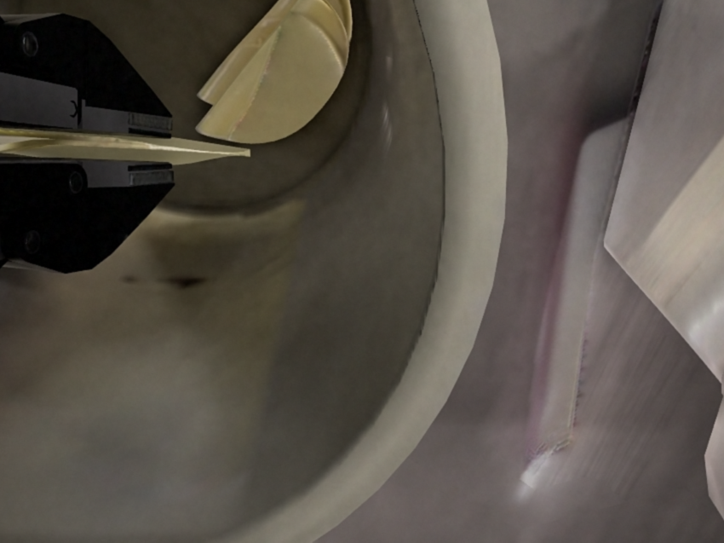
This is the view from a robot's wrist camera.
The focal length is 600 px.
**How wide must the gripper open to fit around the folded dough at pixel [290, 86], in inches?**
1.6

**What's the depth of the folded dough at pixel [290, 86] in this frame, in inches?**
10.8

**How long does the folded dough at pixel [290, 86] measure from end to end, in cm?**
7.8

